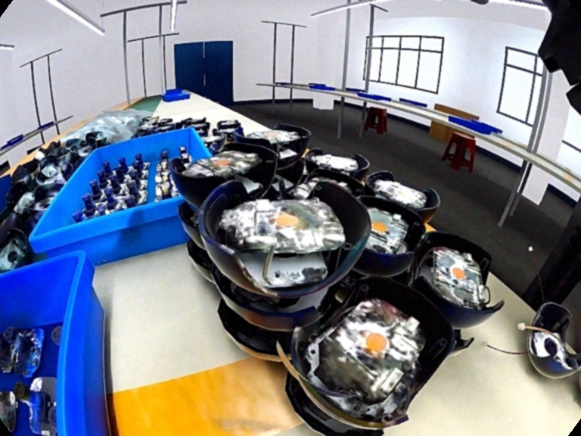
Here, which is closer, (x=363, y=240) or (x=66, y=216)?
(x=363, y=240)

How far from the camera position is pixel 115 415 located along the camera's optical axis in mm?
103

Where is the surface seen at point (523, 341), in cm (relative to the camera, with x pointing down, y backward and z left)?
(13.1, -14.8, -24.6)

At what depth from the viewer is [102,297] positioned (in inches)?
7.62

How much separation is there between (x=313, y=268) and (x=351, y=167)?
0.680 feet

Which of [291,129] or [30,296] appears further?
[291,129]

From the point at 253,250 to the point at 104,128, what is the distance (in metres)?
1.343

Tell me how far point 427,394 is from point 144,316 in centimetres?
25.1

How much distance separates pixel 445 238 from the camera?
0.175 meters

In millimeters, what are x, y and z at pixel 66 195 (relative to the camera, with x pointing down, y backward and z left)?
(-34, -261, 343)

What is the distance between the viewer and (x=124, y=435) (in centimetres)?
9.2

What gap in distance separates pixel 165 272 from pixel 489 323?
0.353 metres

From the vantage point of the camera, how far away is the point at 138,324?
0.177 meters

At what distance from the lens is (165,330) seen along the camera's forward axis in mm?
177

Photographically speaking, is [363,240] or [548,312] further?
[548,312]

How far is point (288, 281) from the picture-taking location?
110 millimetres

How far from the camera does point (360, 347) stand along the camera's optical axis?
0.102 meters
